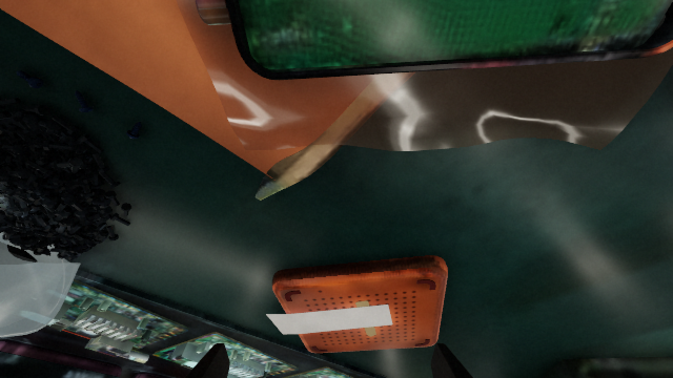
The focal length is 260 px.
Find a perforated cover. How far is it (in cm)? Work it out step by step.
Location: (376, 287)
Opposite edges: (283, 309), (443, 300)
Apparent size = √((443 - 283)² + (309 - 300)²) = 160 px
Physical size ≈ 12.2 cm
Depth = focal length · physical size / apparent size = 260 · 12.2 / 160 = 19.8 cm
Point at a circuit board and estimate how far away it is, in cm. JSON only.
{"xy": [118, 318], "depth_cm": 22.8}
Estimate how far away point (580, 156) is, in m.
0.133
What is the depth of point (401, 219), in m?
0.162
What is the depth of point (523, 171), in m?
0.139
